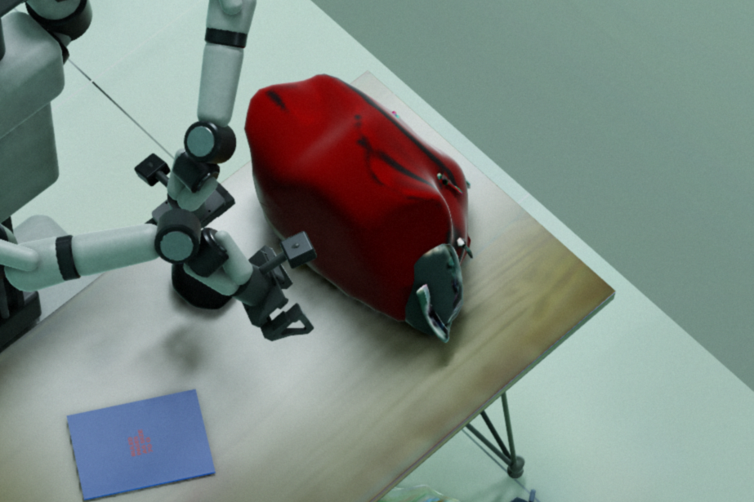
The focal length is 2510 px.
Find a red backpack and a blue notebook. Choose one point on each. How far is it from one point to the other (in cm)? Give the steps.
Red backpack: at (345, 195), depth: about 394.1 cm
Blue notebook: at (180, 440), depth: about 398.8 cm
Offset across the image: about 46.9 cm
Depth offset = 398.8 - 394.1 = 4.7 cm
Distance = sqrt(offset across the image^2 + depth offset^2) = sqrt(46.9^2 + 4.7^2) = 47.1 cm
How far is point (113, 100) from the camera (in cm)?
520.0
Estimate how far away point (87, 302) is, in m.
4.121
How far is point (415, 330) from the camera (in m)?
4.110
